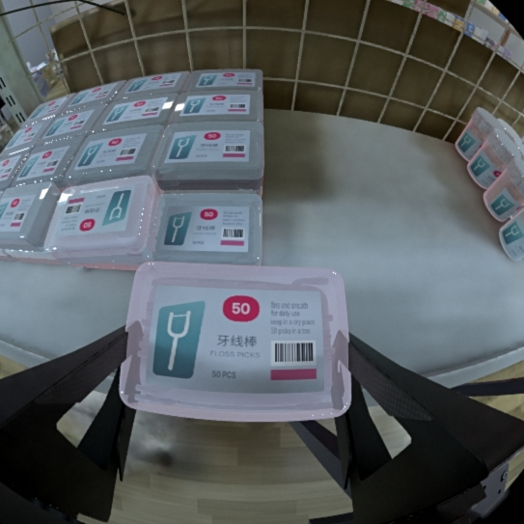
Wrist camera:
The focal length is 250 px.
Input: Say how the jaws should travel, in their own frame, to arrive at the wire mesh near column 251, row 27. No need to be exact. Spell it out.
Output: Right by one centimetre, up by twenty centimetres and forward by twenty centimetres.
Input: how much left or right till im lined up with the tub near column 518, row 166
No need to be exact. Spell it out.
Output: Right by thirty-one centimetres.
Input: Left or right: where is the box near column 227, row 79 relative to the jaws?
Output: Left.
Input: Is the gripper going to be short of the tub near column 518, row 166 even after moving 5.3 centimetres in the direction it points? Write 1 for yes and 0 for no.
Output: 1
